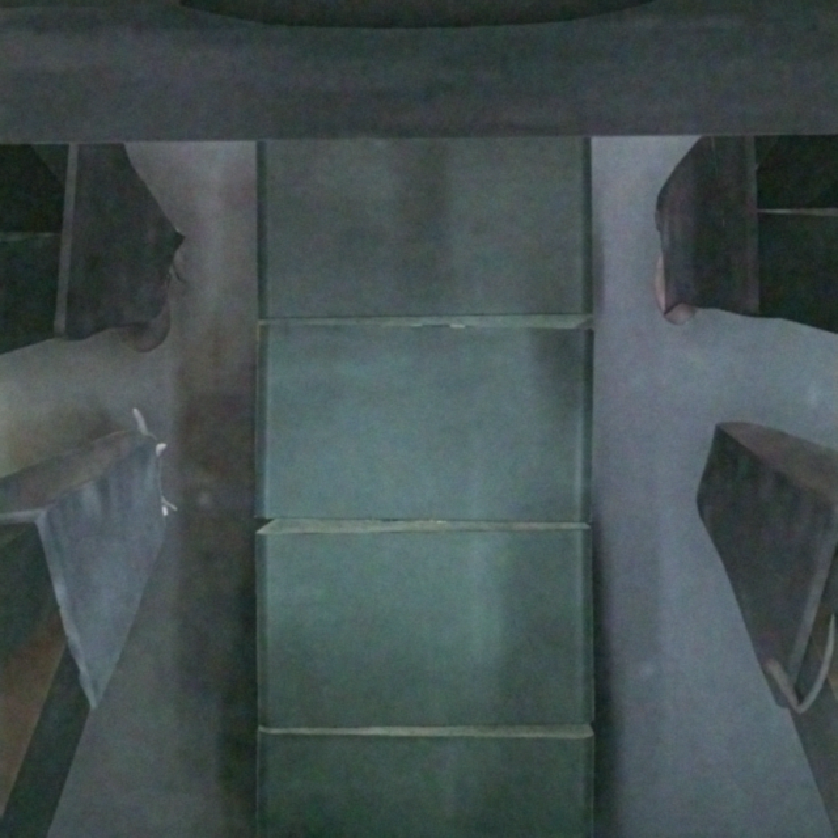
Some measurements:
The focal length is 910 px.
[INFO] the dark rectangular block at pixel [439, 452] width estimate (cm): 2.1
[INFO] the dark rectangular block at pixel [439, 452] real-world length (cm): 3.6
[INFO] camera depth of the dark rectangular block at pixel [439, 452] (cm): 9.8
